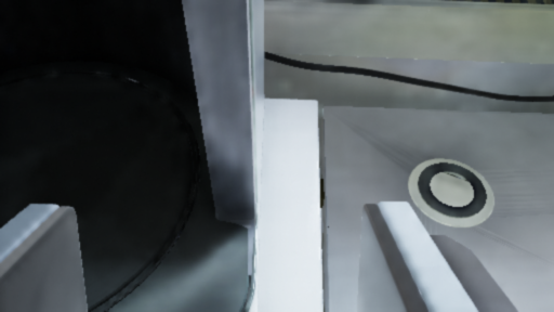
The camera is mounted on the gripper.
Prompt: How do point (502, 168) and point (33, 199) compare, which is closer to the camera?
Response: point (33, 199)

Prompt: Can you tell how far point (146, 220) is from the camera? Report lengths in inches.
Response: 7.6

Prompt: Is point (67, 82) further away from the camera than point (475, 200)? True or false?
Response: False.

Prompt: depth from camera for point (530, 274)
Report lengths in inches.
Response: 14.6

Prompt: Estimate the camera's range to point (297, 171). Report lengths in inches.
Response: 10.6

Prompt: Estimate the distance that separates point (530, 274) and point (297, 171). Report lengths in inches.
Response: 9.3

